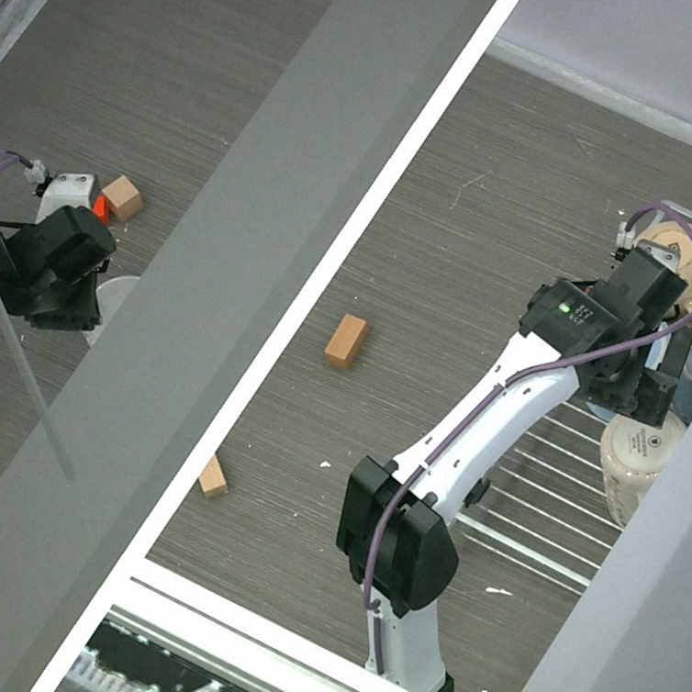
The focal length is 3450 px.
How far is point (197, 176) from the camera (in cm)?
372.3
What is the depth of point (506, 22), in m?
3.767
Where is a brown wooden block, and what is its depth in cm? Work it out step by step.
Position in the image: (340, 350)
Edge pixels: (333, 365), (359, 319)
Span in pixels = √((359 − 333)² + (365 − 319)²) = 53 px
Actual span ≈ 5.5 cm
Distance = focal length × actual span / span in pixels = 3450 × 5.5 / 53 = 358.0 cm
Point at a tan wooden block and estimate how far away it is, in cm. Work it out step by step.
Position in the image: (121, 199)
Edge pixels: (112, 183), (133, 213)
Span in pixels = √((133 − 112)² + (213 − 183)²) = 37 px
Actual span ≈ 4.1 cm
Distance = focal length × actual span / span in pixels = 3450 × 4.1 / 37 = 382.3 cm
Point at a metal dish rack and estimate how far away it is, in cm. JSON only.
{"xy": [479, 489], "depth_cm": 341.0}
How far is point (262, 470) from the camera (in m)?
3.539
